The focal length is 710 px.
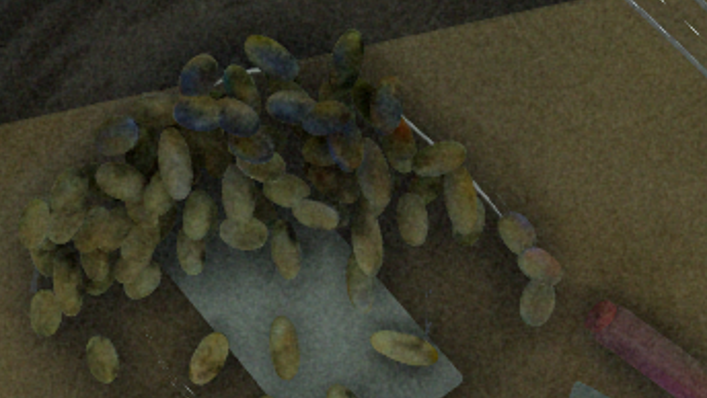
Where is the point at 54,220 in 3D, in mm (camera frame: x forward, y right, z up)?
(178, -78, -5)

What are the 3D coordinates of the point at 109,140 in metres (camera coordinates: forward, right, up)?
(0.177, -0.063, 0.015)

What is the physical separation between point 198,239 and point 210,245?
0.54 inches

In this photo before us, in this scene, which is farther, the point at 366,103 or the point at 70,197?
the point at 366,103

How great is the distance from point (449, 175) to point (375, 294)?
40 millimetres

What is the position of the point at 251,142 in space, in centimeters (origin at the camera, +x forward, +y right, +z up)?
(18.3, -2.6, 1.5)

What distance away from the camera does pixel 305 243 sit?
206mm

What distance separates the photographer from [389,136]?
19.9 centimetres

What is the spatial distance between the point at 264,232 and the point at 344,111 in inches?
1.52

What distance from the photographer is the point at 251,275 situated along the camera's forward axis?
0.669 feet

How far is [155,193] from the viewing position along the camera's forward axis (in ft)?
0.59

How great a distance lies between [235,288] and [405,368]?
0.06 meters

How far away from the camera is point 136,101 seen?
18.4 cm

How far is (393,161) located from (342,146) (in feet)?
0.06

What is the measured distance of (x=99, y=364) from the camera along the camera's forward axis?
193 mm

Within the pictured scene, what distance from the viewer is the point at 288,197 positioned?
19.0 centimetres

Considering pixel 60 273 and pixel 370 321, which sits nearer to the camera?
pixel 60 273

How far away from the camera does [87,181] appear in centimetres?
18.0

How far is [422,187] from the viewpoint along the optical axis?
20.6 centimetres
